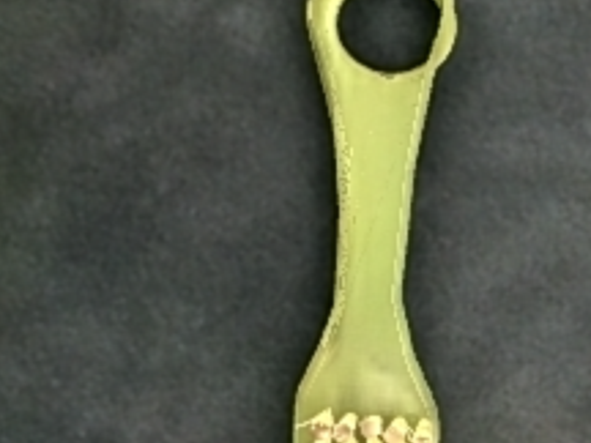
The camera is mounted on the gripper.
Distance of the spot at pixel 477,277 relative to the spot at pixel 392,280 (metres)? Roughly 0.020 metres in a straight line.
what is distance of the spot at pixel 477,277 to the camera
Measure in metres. Approximately 0.224 metres.
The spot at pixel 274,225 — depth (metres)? The depth is 0.226 metres.
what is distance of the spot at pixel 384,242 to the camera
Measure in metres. Its depth is about 0.218 metres.
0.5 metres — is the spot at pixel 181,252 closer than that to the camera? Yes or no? yes
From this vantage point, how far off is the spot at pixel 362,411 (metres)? Around 0.222 metres.
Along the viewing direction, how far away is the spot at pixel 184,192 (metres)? Looks like 0.226 metres.
